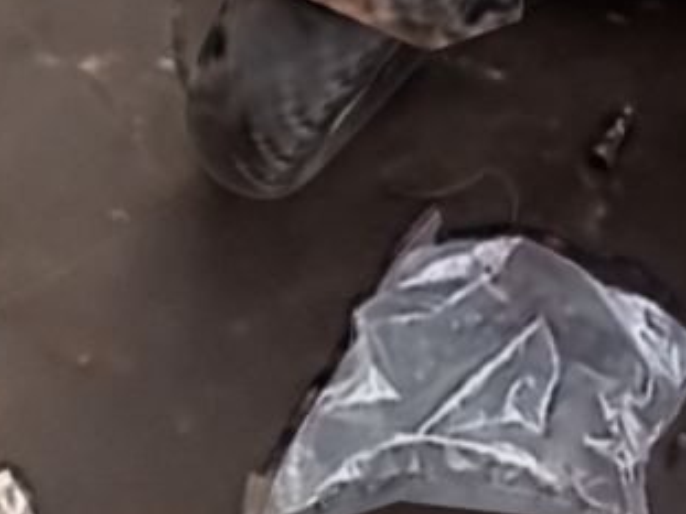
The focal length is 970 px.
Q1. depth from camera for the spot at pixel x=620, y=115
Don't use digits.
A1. eight hundred eighty-three millimetres

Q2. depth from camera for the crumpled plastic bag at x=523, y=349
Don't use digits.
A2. six hundred ninety-eight millimetres

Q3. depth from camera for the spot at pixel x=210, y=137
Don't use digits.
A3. five hundred eighty millimetres

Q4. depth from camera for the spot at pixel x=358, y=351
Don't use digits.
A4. six hundred ninety-six millimetres

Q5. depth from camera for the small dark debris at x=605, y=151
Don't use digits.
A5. eight hundred fifty millimetres

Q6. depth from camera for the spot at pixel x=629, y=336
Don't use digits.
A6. six hundred eighty-nine millimetres

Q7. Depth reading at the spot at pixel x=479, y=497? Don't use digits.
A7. six hundred thirty-nine millimetres

